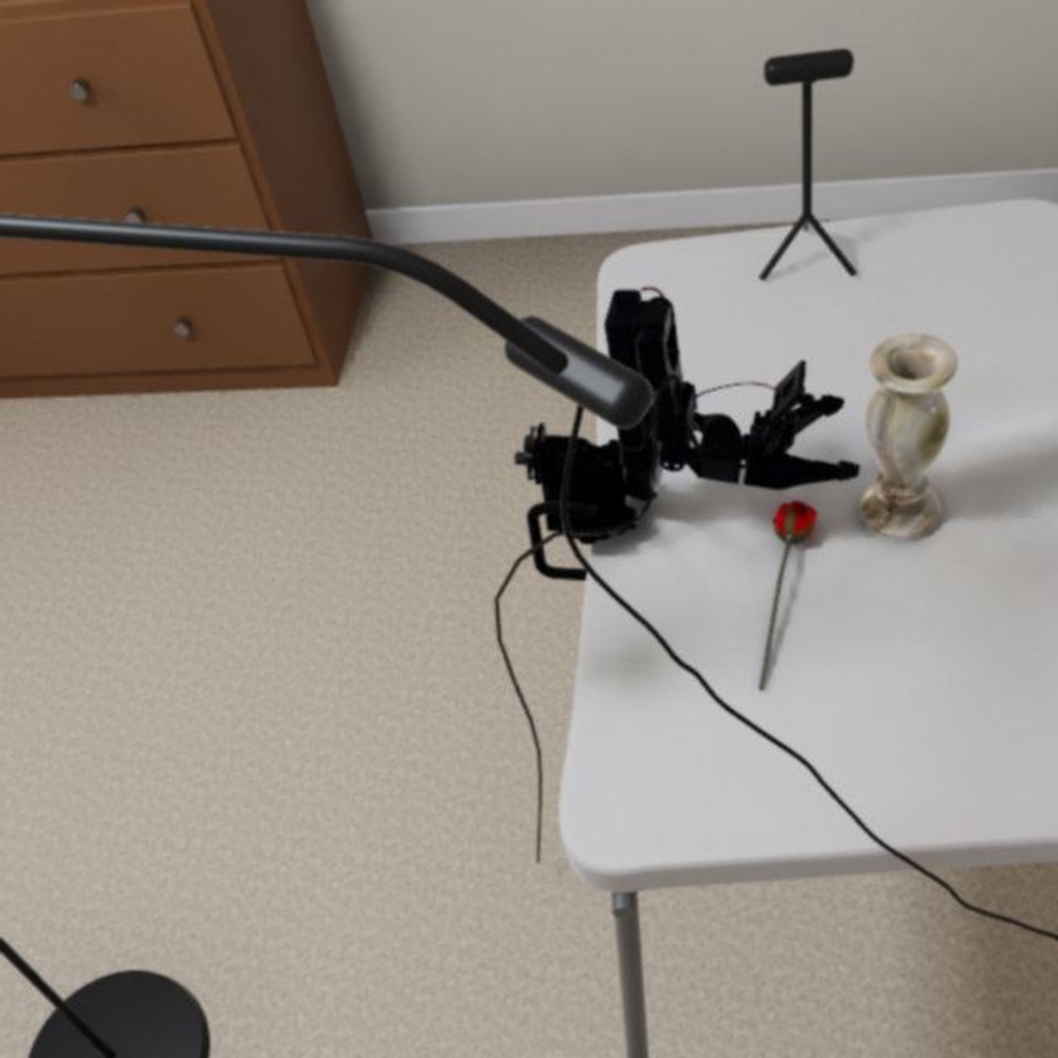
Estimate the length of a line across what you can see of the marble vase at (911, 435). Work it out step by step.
Real size ≈ 7.0 cm
Edge pixels: (866, 432), (946, 439)
Size in pixels = √((946 - 866)² + (439 - 432)²) = 80 px
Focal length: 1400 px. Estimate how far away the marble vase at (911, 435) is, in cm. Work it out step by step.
Depth = focal length · real size / size in pixels = 1400 · 7.0 / 80 = 122.5 cm
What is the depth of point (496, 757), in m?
2.17
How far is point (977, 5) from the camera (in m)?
2.53
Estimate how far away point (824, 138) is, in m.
2.77
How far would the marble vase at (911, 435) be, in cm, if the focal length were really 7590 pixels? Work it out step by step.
Depth = focal length · real size / size in pixels = 7590 · 7.0 / 80 = 664.1 cm
